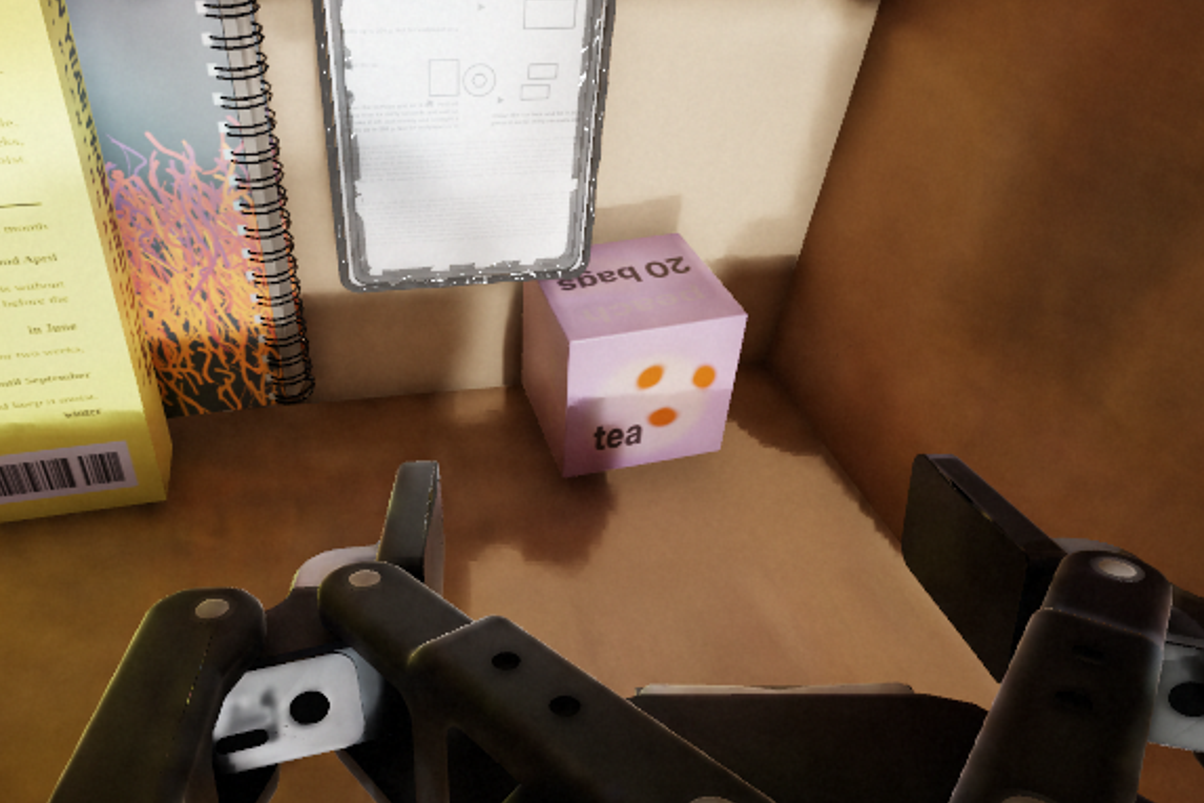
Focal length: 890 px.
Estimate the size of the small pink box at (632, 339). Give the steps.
Actual size ≈ 8.3 cm
Edges: (616, 241), (653, 462)
Apparent size = √((653 - 616)² + (462 - 241)²) = 224 px
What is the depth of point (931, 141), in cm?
28.8
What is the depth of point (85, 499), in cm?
29.7
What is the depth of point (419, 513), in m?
0.137
